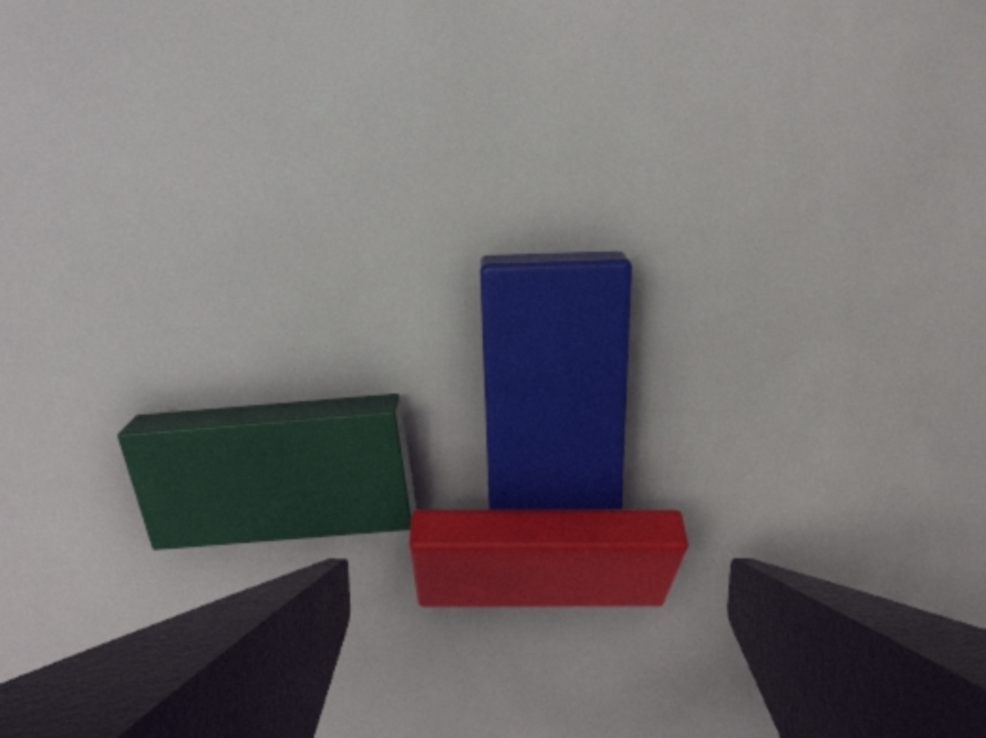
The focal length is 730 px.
Operator: need width of the blue domino brick @ (x=570, y=396)
Reply in plain English.
Robot: The blue domino brick @ (x=570, y=396): about 0.8 inches.
Operator: How big is the red domino brick @ (x=564, y=553) along its longest side? Reply in plain English.
Robot: About 1.6 inches.
Operator: Does the green domino brick @ (x=260, y=494) surpass 0.3 inches in width?
Robot: yes
Operator: how long the green domino brick @ (x=260, y=494) is? Reply in plain English.
Robot: Probably 1.7 inches.
